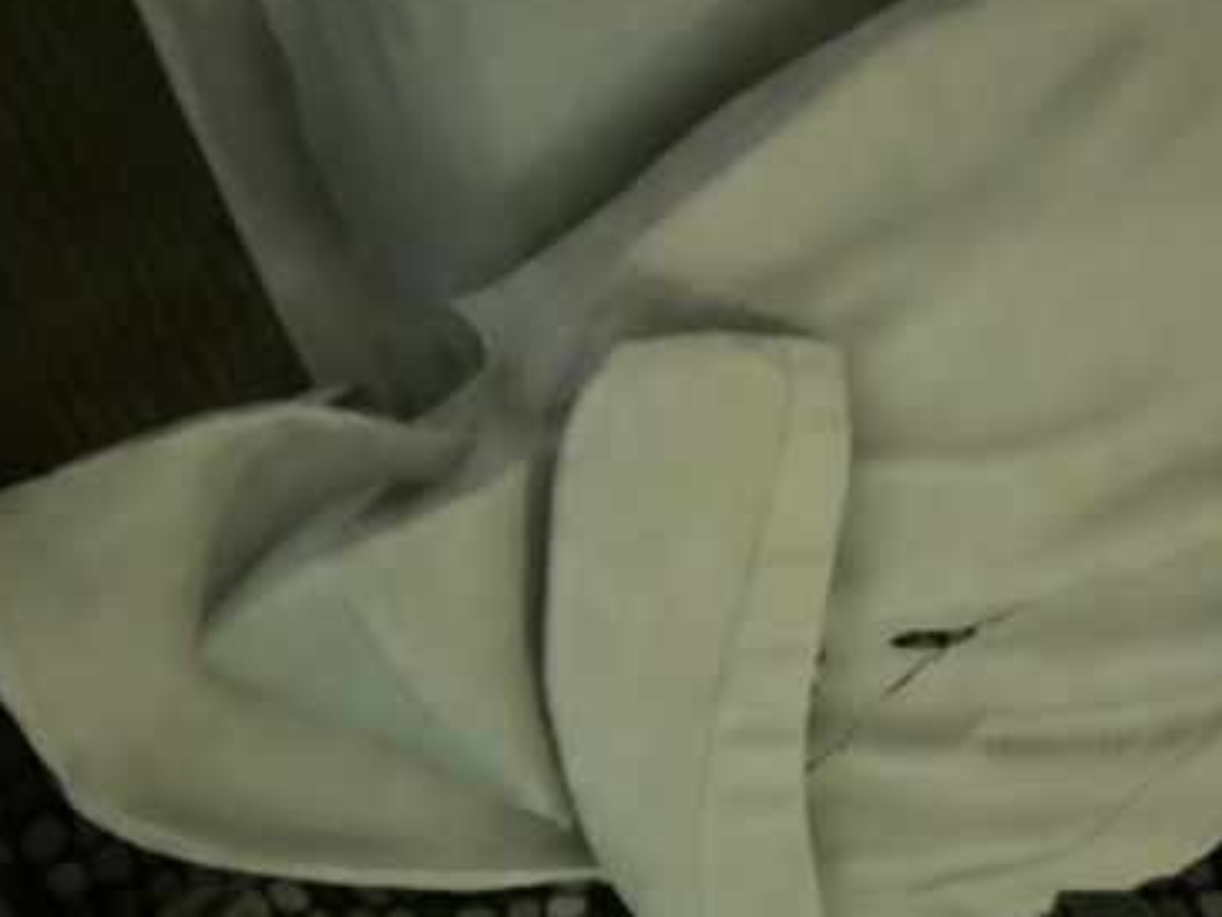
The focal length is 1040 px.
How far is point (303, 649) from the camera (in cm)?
20.3
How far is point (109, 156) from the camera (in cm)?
74.6
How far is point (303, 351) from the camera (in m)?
0.348
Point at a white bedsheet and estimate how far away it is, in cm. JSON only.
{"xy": [857, 330], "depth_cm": 19.0}
